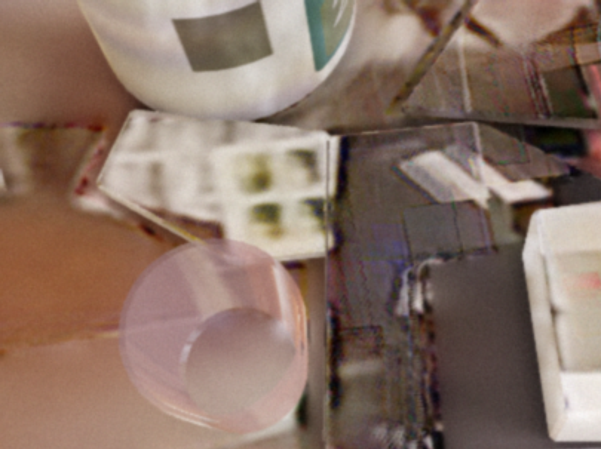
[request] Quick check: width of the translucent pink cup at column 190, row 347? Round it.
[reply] The real width of the translucent pink cup at column 190, row 347 is roughly 7 centimetres.
